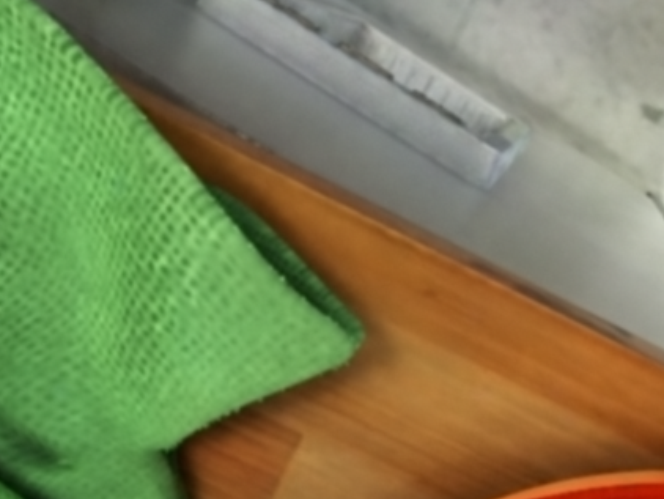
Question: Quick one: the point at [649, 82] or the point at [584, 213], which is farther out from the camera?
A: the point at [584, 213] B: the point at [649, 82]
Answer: B

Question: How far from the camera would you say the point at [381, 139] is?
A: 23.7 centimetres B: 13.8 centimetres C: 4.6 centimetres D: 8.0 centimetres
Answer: A

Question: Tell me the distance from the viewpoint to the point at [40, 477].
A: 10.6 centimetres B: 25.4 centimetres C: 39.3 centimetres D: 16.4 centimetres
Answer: D

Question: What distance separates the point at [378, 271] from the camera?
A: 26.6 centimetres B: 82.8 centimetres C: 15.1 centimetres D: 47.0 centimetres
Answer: C

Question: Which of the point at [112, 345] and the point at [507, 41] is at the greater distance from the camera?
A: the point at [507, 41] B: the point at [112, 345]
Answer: A

